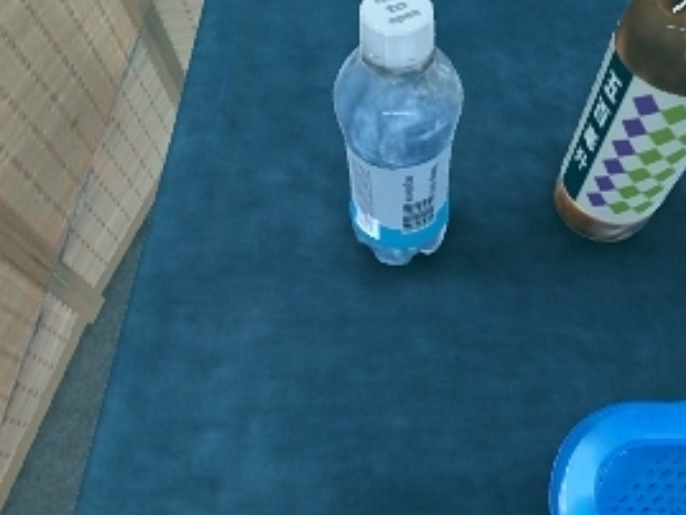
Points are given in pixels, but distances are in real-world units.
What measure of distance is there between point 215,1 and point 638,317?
416 millimetres

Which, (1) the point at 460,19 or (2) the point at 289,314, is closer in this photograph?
(2) the point at 289,314

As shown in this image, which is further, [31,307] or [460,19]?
[31,307]

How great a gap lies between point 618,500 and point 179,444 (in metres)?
0.229

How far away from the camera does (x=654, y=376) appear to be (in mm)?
302

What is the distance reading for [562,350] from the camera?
0.316 metres

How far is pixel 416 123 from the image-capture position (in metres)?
0.243

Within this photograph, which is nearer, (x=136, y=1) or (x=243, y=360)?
(x=243, y=360)

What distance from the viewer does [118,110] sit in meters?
1.192

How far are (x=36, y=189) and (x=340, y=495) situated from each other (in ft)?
3.074

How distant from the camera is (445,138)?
257 millimetres

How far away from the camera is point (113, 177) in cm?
121.6

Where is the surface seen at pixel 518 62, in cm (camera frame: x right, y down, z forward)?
(14.0, -15.3, 43.3)

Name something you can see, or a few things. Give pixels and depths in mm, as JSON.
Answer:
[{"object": "clear water bottle", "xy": [388, 187], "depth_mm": 282}]

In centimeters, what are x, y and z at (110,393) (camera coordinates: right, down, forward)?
(-12.9, 7.8, 33.4)

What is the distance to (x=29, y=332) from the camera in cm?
107.6

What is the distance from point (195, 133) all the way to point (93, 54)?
2.625 ft

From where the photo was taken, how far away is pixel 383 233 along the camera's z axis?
1.049 feet
